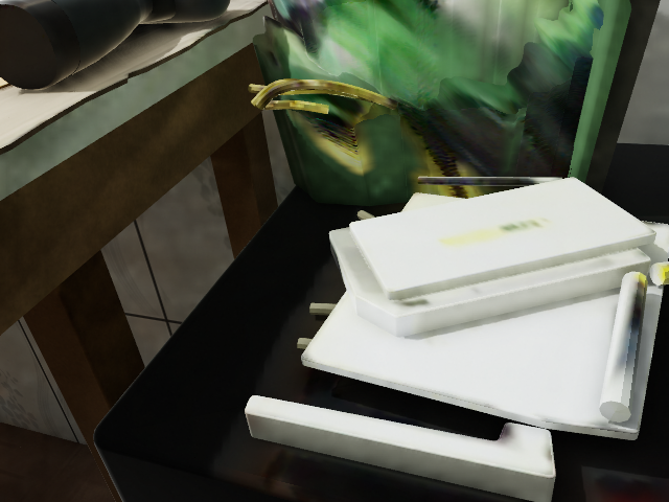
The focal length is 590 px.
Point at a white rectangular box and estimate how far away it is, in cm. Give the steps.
Location: (500, 235)
Edge pixels: (366, 262), (622, 209)
Span in the image = sqrt((622 - 366)^2 + (262 - 209)^2) = 261 px
Actual span ≈ 15.5 cm
Distance = focal length * actual span / span in the image = 590 * 15.5 / 261 = 35.0 cm
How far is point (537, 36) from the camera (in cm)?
37.9
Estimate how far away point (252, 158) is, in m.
0.60
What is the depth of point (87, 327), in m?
0.40
